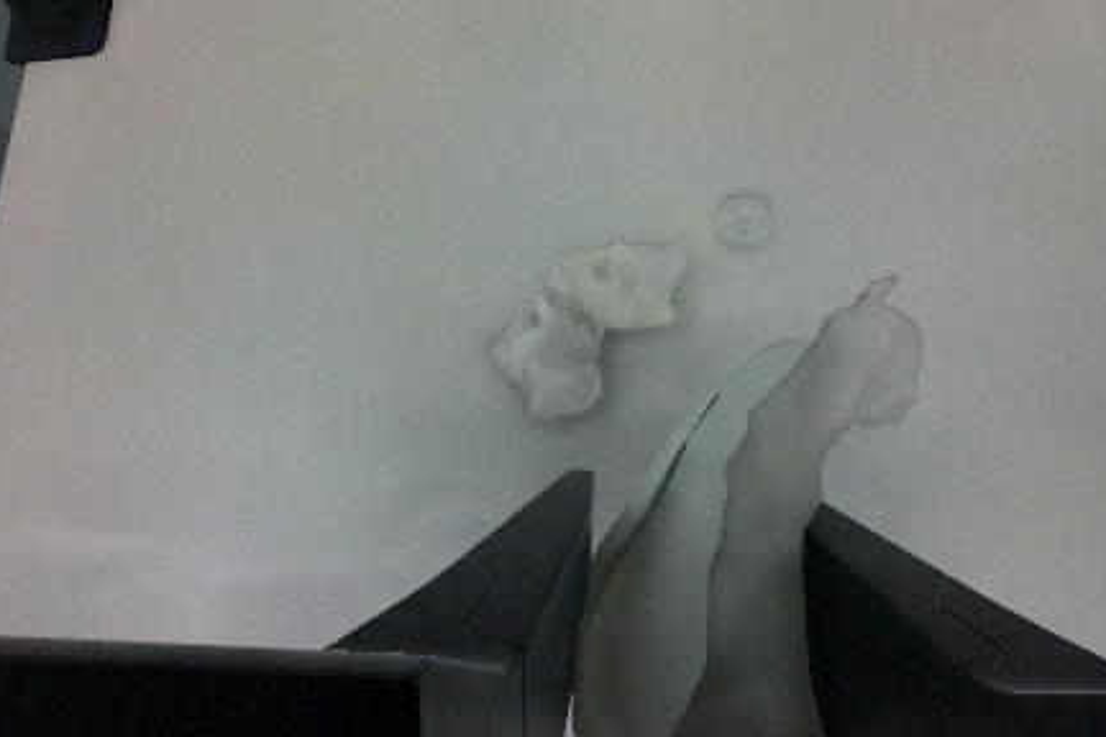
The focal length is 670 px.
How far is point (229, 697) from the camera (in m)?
0.031
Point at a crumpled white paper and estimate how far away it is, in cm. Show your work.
Pixel: (561, 354)
Opposite edges: (515, 391), (658, 243)
Apparent span = √((658 - 515)² + (391 - 243)²) = 206 px
Real span ≈ 10.0 cm
Distance = focal length · real span / apparent span = 670 · 10.0 / 206 = 32.5 cm
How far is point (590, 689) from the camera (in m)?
0.091
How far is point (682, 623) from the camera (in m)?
0.074
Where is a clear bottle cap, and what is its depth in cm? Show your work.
Pixel: (743, 213)
Opposite edges: (714, 218), (775, 218)
Apparent span = 775 - 714 = 61 px
Real span ≈ 3.1 cm
Distance = focal length · real span / apparent span = 670 · 3.1 / 61 = 34.0 cm
